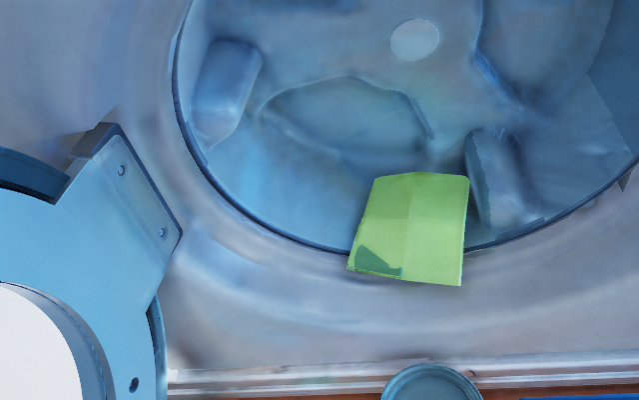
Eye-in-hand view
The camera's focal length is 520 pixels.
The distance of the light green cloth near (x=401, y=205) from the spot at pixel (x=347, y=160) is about 67 millimetres.
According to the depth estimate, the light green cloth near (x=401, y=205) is 321 millimetres from the camera.
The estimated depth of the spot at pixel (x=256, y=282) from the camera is 306 millimetres.
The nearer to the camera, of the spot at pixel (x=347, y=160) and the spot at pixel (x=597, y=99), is the spot at pixel (x=597, y=99).
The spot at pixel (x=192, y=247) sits 280 millimetres from the camera.
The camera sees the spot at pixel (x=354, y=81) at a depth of 331 millimetres.
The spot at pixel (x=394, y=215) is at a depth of 321 millimetres.
